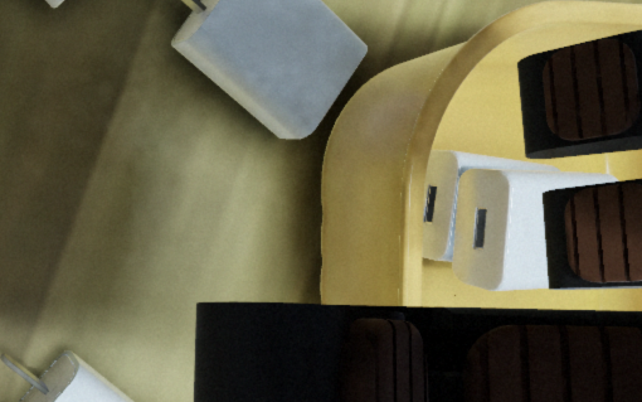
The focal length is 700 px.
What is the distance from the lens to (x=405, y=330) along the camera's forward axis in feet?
0.199

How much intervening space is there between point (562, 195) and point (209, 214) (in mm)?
110

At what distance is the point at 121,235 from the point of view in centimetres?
20.4

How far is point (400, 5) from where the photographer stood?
0.247m

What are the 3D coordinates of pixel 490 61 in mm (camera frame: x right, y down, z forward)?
(56, -47, 247)

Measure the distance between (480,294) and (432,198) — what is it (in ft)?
0.166

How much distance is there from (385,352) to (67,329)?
0.165 metres

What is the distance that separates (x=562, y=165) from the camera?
0.288 m

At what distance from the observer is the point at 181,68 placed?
0.209 m

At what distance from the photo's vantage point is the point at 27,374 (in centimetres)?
18.0

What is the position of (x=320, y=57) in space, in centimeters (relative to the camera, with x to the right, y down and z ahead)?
(-0.1, -4.2, 20.7)

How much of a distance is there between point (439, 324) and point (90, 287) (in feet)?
0.493

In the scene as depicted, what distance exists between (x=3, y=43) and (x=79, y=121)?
2.9 cm

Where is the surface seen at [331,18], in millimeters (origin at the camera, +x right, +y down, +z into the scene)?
(2, -53, 208)

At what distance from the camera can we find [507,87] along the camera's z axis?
26.9 cm

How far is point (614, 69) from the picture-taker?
136 millimetres

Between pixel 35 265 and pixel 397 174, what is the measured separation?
104 millimetres

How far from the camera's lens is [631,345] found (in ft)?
0.234
